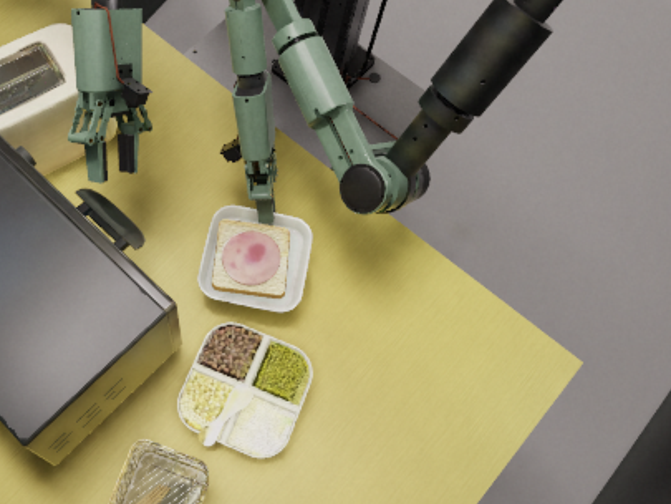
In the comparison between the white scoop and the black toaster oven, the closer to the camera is the black toaster oven.
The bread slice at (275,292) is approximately 11 cm in width.
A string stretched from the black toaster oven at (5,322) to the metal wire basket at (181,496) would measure 33 cm.
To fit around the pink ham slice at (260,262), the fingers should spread 9 cm.
